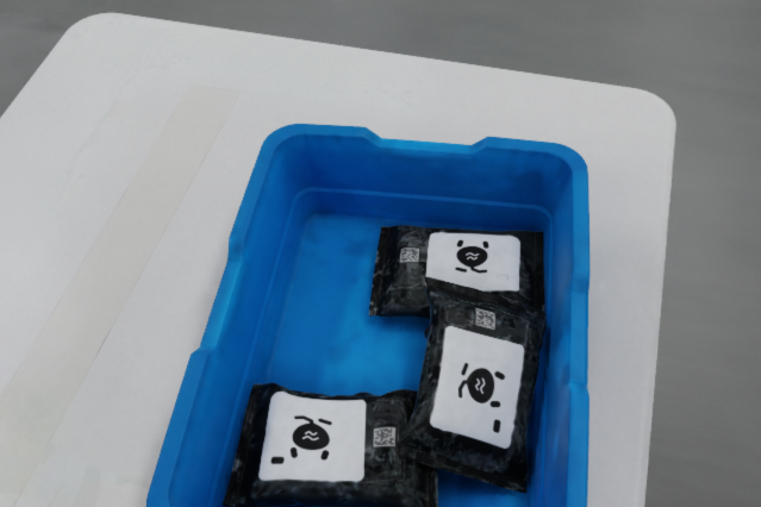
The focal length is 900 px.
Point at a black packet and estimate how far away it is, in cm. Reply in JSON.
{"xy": [343, 459], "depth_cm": 55.1}
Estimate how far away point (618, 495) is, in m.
0.57
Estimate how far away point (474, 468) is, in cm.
55.9
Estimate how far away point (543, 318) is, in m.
0.62
